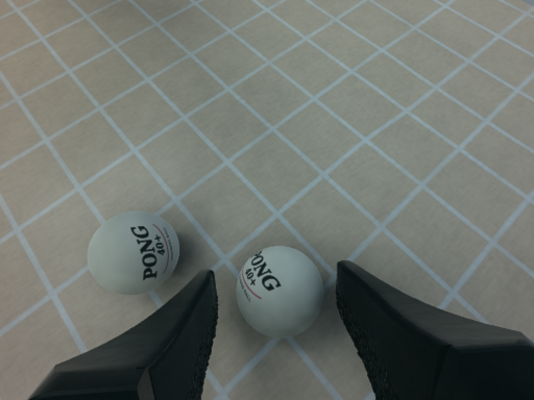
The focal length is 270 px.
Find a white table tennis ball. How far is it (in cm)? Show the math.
Position in the image: (292, 277)
Endpoints: (280, 245), (280, 337)
Apparent span = 337 − 245 = 92 px
Real span ≈ 3.7 cm
Distance from the camera = focal length × real span / apparent span = 270 × 3.7 / 92 = 10.9 cm
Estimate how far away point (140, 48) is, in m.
0.21
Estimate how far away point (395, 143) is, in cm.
17.8
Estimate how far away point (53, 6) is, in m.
0.23
